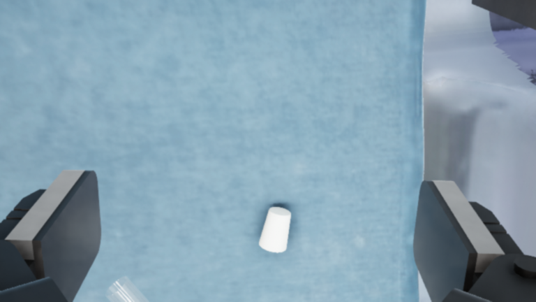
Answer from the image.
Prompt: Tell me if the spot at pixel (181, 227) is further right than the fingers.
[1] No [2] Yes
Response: 1

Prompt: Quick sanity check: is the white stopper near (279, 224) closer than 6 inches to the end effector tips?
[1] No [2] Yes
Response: 1

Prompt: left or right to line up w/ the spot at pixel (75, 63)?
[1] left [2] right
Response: 1

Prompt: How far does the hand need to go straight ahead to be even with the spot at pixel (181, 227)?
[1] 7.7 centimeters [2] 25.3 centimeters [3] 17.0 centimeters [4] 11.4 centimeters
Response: 2

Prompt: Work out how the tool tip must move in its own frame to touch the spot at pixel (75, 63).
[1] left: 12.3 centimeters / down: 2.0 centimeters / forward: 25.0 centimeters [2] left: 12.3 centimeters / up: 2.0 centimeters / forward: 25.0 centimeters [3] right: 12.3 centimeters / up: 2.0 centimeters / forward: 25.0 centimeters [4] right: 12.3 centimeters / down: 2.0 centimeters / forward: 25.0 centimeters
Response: 1

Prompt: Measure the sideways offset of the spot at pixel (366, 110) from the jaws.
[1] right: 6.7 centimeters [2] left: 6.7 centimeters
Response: 1

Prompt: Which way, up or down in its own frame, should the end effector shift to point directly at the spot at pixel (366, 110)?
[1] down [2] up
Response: 1

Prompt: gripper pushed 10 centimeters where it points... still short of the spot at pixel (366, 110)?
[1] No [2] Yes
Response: 2

